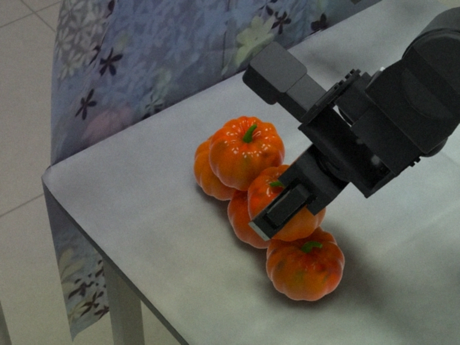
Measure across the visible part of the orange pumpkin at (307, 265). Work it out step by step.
Real span ≈ 8.6 cm
Edge pixels: (268, 277), (343, 255)
Apparent span = √((343 - 268)² + (277 - 255)²) = 78 px
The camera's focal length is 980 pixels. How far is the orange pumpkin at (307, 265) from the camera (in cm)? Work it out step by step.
Depth = focal length · real span / apparent span = 980 · 8.6 / 78 = 108.1 cm
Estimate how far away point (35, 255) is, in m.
2.09
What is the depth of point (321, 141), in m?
0.94
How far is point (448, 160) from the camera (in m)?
1.25
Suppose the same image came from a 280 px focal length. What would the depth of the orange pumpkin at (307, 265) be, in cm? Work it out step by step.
Depth = focal length · real span / apparent span = 280 · 8.6 / 78 = 30.9 cm
